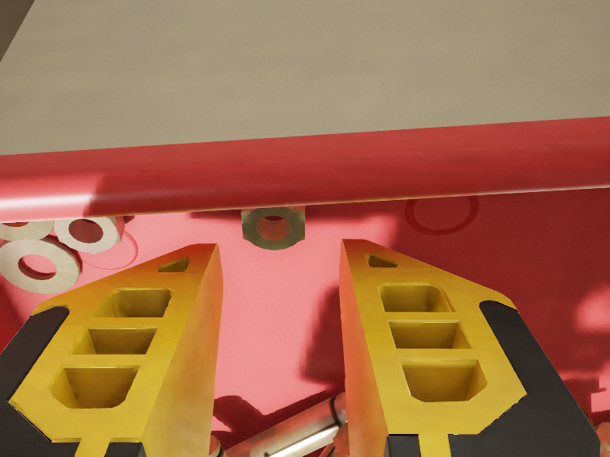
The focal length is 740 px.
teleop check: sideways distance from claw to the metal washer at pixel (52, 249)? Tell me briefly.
Probably 2.1 inches left.

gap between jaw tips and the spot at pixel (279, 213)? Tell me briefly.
Around 0.4 inches to the spot at pixel (279, 213).

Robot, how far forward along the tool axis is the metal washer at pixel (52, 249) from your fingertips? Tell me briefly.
The metal washer at pixel (52, 249) is 0.5 inches ahead.

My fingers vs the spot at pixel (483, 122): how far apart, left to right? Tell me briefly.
Close to 1.8 inches right.

